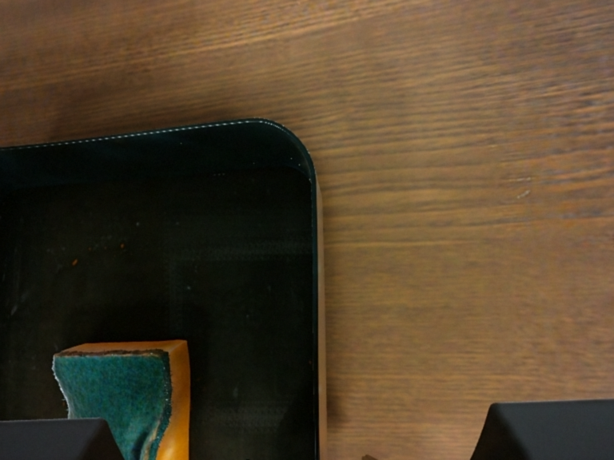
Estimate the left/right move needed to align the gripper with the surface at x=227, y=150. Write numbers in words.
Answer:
Three centimetres left.
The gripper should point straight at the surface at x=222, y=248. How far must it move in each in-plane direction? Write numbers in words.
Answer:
Four centimetres left; six centimetres up.
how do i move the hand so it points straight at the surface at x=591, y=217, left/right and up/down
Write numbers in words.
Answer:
Eleven centimetres right; eight centimetres up.
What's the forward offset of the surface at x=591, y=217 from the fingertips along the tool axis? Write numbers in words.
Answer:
Three centimetres.
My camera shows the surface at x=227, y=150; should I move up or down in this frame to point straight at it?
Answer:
Up.
